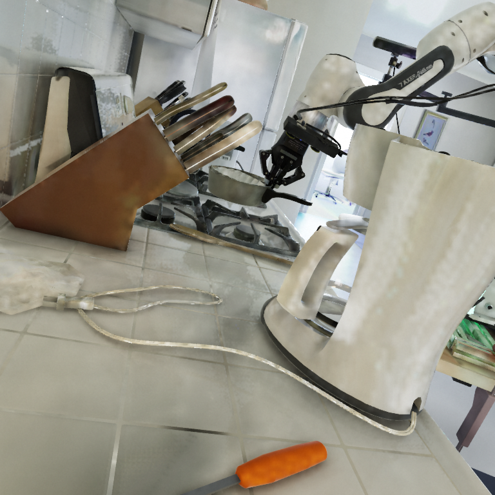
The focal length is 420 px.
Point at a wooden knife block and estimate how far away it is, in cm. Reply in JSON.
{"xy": [137, 171], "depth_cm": 66.3}
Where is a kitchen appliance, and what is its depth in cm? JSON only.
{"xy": [452, 236], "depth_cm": 40.1}
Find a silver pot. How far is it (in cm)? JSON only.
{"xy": [235, 194], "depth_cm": 96.5}
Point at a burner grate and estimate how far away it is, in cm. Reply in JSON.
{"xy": [283, 230], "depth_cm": 109.2}
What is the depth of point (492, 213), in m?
0.39
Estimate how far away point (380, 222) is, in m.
0.43
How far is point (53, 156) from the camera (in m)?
0.77
